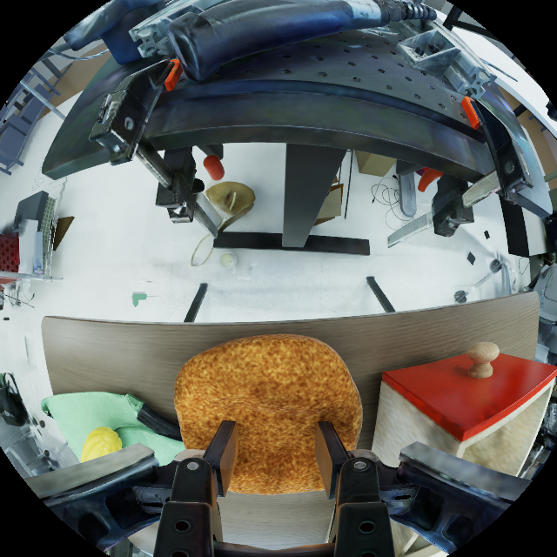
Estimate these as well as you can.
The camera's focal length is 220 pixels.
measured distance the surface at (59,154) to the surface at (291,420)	0.293m
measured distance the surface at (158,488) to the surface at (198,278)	0.866m
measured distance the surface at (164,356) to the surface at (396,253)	0.935m
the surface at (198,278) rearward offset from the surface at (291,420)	0.761m
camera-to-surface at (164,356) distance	0.149m
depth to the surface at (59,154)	0.118m
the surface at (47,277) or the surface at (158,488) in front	the surface at (158,488)
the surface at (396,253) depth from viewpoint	0.857m
